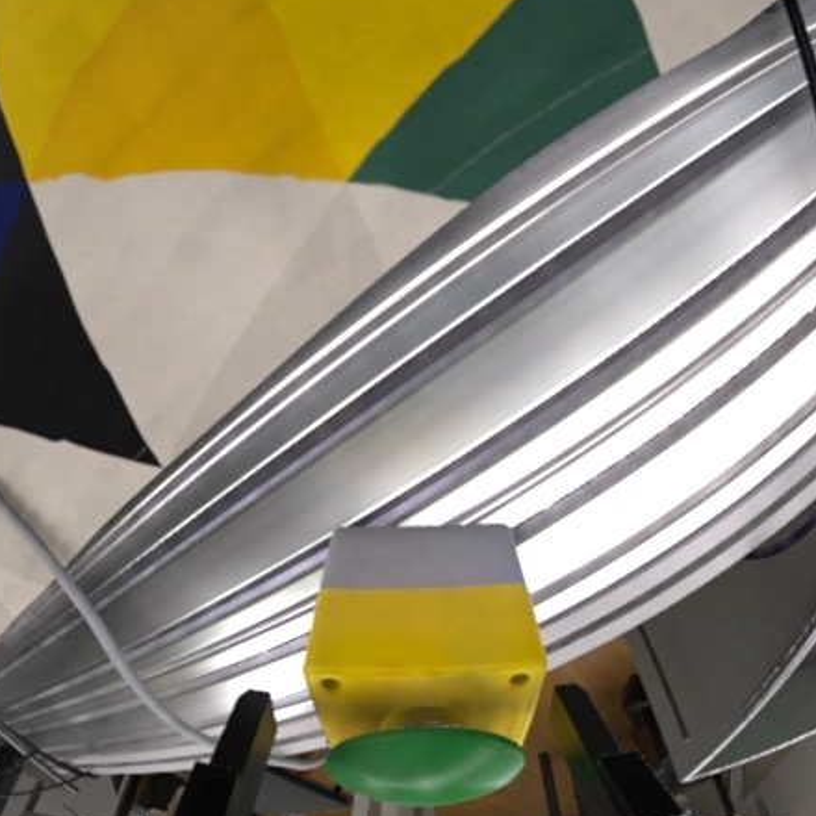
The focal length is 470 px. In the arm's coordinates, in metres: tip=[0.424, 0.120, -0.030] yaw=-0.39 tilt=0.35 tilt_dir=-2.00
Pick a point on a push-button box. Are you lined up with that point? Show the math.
Push-button box: pixel (412, 614)
Spot straight below the gripper: (415, 704)
Error right in the picture ≈ -0.001 m
Error up in the picture ≈ 0.019 m
Picture right, in the arm's axes = (cos(yaw), sin(yaw)) = (cos(-0.39), sin(-0.39)) = (0.925, -0.380)
Picture up, in the arm's axes = (-sin(yaw), cos(yaw)) = (0.380, 0.925)
Move = error right × picture right + error up × picture up = -0.001 × (0.925, -0.380) + 0.019 × (0.380, 0.925) = (0.006, 0.018) m
New position = tip + move = (0.424, 0.120) + (0.006, 0.018) = (0.430, 0.138) m
Length of the move = √(0.006² + 0.018²) = 0.019 m
Lined up (within 0.02 m)? 0.019 < 0.02, so yes
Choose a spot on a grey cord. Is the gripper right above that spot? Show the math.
Grey cord: pixel (147, 692)
Spot straight below the gripper: (415, 704)
Error right in the picture ≈ -0.149 m
Error up in the picture ≈ -0.100 m (as if seen from straight overhead; perspective puts the point's pixel above the landing spot)
Picture right, in the arm's axes = (cos(yaw), sin(yaw)) = (cos(-0.39), sin(-0.39)) = (0.925, -0.380)
Picture up, in the arm's axes = (-sin(yaw), cos(yaw)) = (0.380, 0.925)
Move = error right × picture right + error up × picture up = -0.149 × (0.925, -0.380) + (-0.100) × (0.380, 0.925) = (-0.176, -0.036) m
New position = tip + move = (0.424, 0.120) + (-0.176, -0.036) = (0.248, 0.084) m
Length of the move = √((-0.176)² + (-0.036)²) = 0.180 m
Lined up (within 0.02 m)? 0.180 ≥ 0.02, so no
